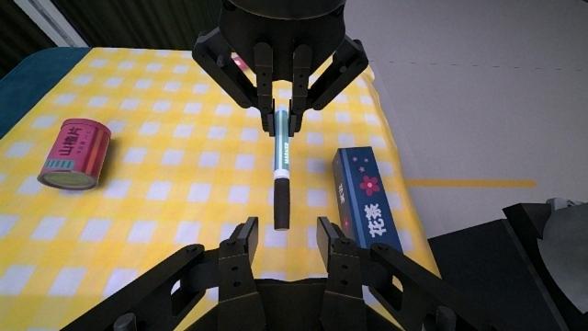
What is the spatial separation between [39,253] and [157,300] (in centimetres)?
29.0

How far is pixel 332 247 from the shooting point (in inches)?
4.37

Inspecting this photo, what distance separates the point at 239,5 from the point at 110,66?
47.6 centimetres

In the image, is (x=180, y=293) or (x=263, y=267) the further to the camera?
(x=263, y=267)

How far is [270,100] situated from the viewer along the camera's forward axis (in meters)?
0.171

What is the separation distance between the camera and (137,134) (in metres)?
0.315

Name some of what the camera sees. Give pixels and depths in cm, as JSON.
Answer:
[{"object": "marker", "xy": [283, 143], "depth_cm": 20.4}]

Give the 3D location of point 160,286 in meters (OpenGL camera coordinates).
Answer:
(-0.051, -0.046, -0.073)

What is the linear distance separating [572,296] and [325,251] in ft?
1.040

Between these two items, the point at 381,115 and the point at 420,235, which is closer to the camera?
the point at 420,235

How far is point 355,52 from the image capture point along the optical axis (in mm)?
144

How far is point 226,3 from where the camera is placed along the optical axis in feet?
0.366

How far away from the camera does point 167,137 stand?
0.316 meters

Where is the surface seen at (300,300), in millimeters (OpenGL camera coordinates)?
(2, -47, -68)

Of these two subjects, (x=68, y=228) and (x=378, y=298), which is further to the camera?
(x=68, y=228)

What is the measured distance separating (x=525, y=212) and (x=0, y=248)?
2.150ft

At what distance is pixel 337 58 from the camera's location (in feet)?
0.484

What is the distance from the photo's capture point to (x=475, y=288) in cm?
31.6
